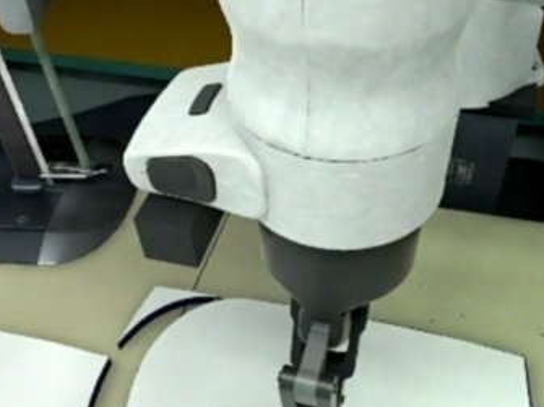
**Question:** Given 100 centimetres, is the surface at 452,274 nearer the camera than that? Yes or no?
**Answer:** Yes

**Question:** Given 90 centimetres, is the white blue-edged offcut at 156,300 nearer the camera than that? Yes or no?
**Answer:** Yes

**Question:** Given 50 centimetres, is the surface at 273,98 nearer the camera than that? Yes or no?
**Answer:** Yes

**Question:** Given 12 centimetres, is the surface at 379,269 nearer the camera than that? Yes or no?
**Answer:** No

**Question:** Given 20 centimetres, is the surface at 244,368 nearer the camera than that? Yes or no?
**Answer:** No

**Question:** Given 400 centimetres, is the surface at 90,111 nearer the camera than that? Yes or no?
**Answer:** Yes

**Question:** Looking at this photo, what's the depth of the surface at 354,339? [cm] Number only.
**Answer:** 31.8

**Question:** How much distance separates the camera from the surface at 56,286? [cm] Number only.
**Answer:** 54.0

